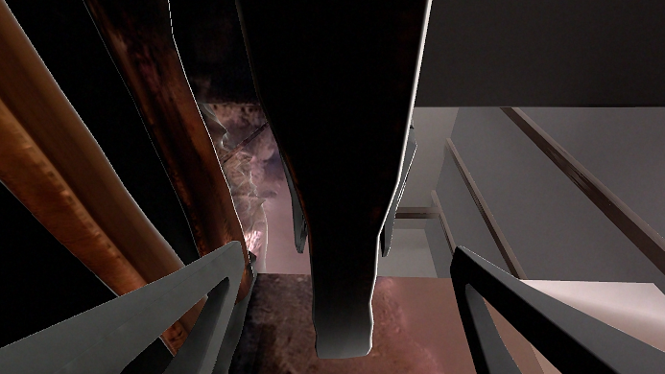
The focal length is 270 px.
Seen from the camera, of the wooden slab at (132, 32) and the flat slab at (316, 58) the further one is the wooden slab.
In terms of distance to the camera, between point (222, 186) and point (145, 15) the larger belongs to point (222, 186).
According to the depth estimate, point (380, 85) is 3.8 in from the camera.
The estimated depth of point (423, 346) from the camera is 18.2 in.
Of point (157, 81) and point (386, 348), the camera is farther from point (386, 348).
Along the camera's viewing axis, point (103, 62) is 8.8 in out.
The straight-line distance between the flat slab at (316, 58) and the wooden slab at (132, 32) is 8.6 in.
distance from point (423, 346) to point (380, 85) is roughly 19.9 in
